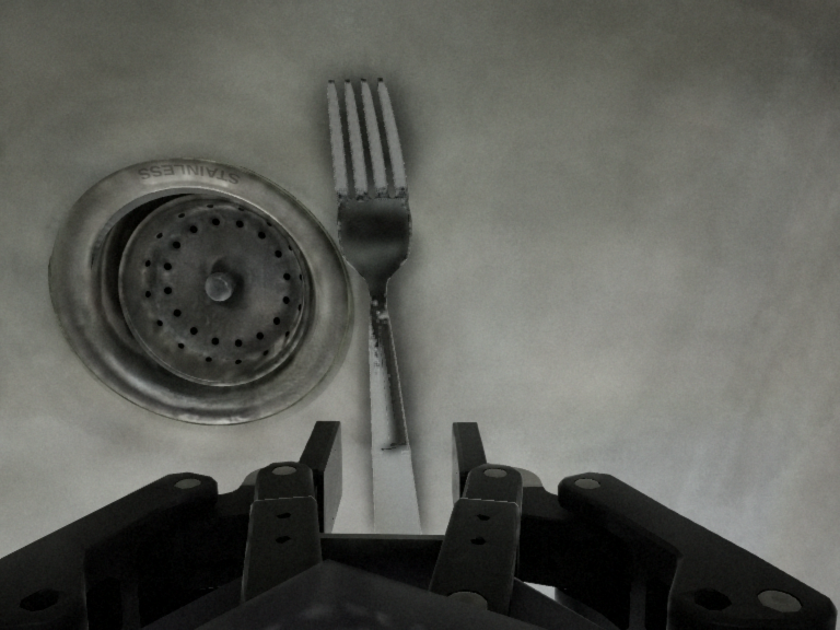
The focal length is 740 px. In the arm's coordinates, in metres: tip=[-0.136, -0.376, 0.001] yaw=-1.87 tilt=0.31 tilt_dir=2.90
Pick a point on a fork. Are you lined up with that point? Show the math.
Fork: pixel (376, 220)
Where the gripper would land: (398, 303)
Gap right in the picture ≈ -0.007 m
Gap up in the picture ≈ 0.034 m
Picture right, in the arm's axes = (cos(yaw), sin(yaw)) = (cos(-1.87), sin(-1.87)) = (-0.295, -0.956)
Picture up, in the arm's axes = (-sin(yaw), cos(yaw)) = (0.956, -0.295)
Move = gap right × picture right + gap up × picture up = -0.007 × (-0.295, -0.956) + 0.034 × (0.956, -0.295) = (0.035, -0.003) m
Goal = tip + move = (-0.136, -0.376) + (0.035, -0.003) = (-0.101, -0.379) m
Length of the move = √(0.035² + (-0.003)²) = 0.035 m
Lined up (within 0.02 m)? 0.035 ≥ 0.02, so no
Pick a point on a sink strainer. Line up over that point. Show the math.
Sink strainer: pixel (195, 287)
Where the gripper would land: (398, 303)
Gap right in the picture ≈ -0.088 m
Gap up in the picture ≈ -0.010 m, after correcting for the viewing angle (in raw pixels, the point is above the landing spot)
Picture right, in the arm's axes = (cos(yaw), sin(yaw)) = (cos(-1.87), sin(-1.87)) = (-0.295, -0.956)
Picture up, in the arm's axes = (-sin(yaw), cos(yaw)) = (0.956, -0.295)
Move = gap right × picture right + gap up × picture up = -0.088 × (-0.295, -0.956) + (-0.010) × (0.956, -0.295) = (0.016, 0.087) m
Goal = tip + move = (-0.136, -0.376) + (0.016, 0.087) = (-0.120, -0.289) m
Length of the move = √(0.016² + 0.087²) = 0.088 m
Lined up already (within 0.02 m)? 0.088 ≥ 0.02, so no
